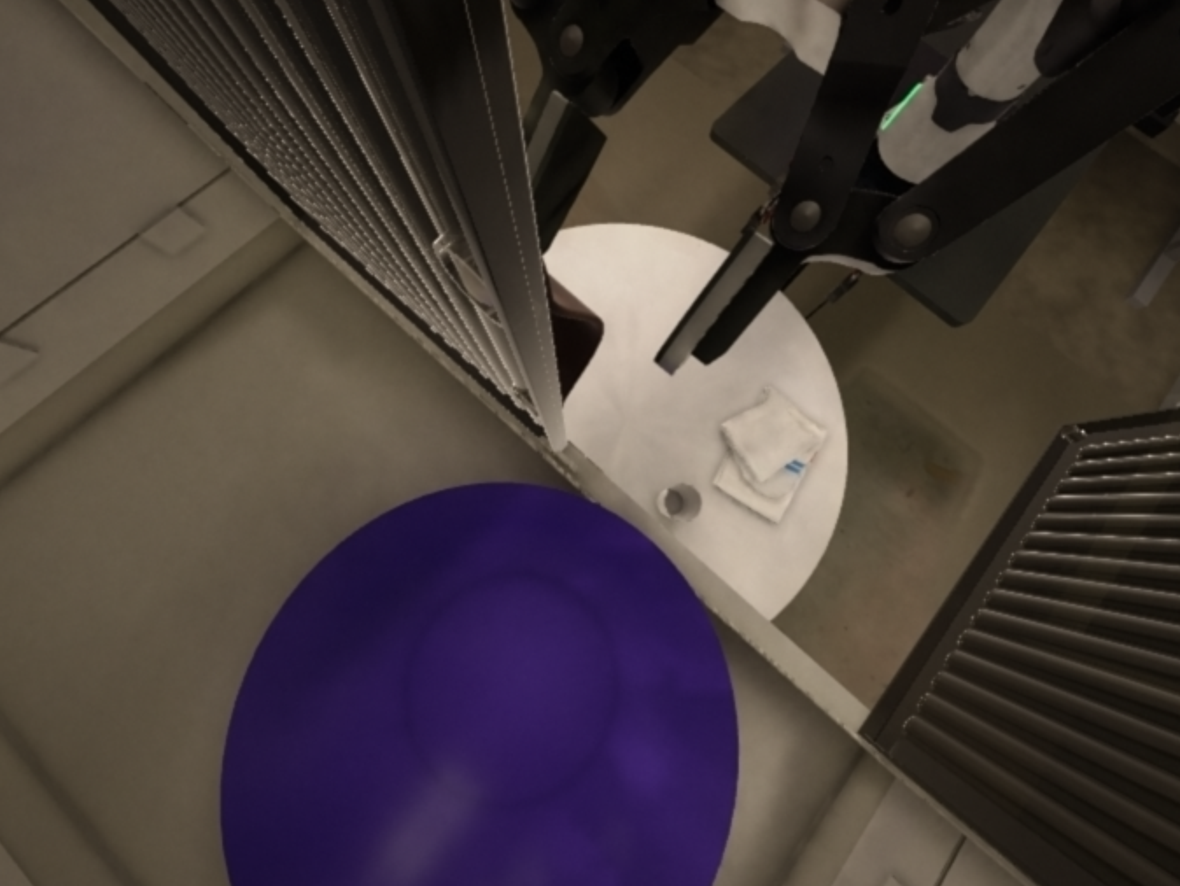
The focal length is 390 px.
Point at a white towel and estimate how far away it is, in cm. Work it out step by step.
Position in the image: (767, 424)
Opposite edges: (740, 414), (797, 476)
Apparent size = sqrt((797 - 740)^2 + (476 - 414)^2) = 84 px
Real size ≈ 15.7 cm
Depth = focal length * real size / apparent size = 390 * 15.7 / 84 = 72.9 cm
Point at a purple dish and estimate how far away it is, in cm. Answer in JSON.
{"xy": [471, 655], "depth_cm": 20.6}
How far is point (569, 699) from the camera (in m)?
0.20
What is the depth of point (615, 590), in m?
0.20
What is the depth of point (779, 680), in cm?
21.5
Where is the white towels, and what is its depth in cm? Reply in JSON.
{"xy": [734, 477], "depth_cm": 76.4}
